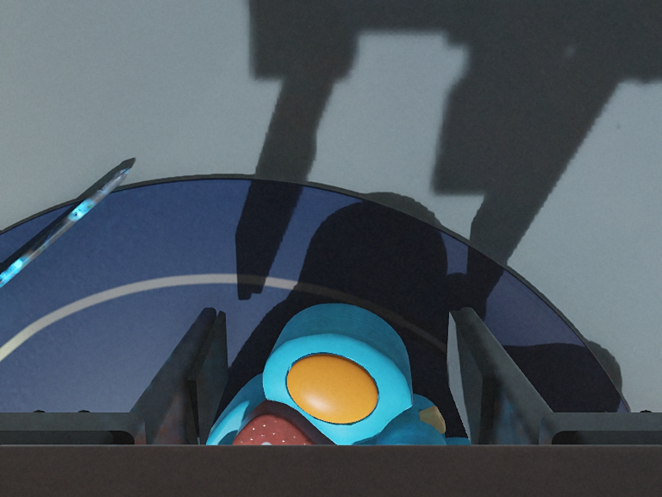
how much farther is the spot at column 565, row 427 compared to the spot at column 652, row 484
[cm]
2.1 cm

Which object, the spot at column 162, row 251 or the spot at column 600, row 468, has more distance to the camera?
the spot at column 162, row 251

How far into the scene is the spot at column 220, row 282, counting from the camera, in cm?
20.4 cm

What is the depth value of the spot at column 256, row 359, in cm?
21.1 cm

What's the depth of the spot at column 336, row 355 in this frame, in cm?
17.7 cm

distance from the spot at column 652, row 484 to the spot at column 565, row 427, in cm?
2.2 cm

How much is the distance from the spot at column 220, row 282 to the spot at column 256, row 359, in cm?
2.8 cm

